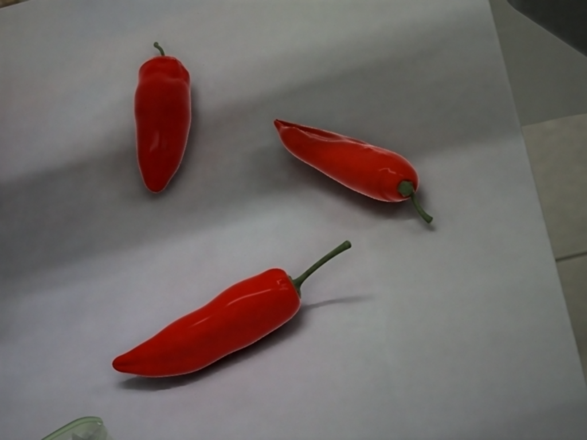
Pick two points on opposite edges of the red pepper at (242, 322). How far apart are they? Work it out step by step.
True span: about 4.0 cm
Edges: (223, 291), (254, 341)
Span in pixels = sqrt((254 - 223)^2 + (341 - 291)^2) = 59 px
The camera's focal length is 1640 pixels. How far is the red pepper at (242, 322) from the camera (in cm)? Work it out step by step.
Depth = focal length * true span / span in pixels = 1640 * 4.0 / 59 = 111.2 cm
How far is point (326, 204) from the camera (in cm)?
115.9
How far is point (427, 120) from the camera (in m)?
1.19
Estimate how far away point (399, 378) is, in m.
1.04
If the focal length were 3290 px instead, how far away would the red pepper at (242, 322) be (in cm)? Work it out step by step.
Depth = focal length * true span / span in pixels = 3290 * 4.0 / 59 = 223.1 cm
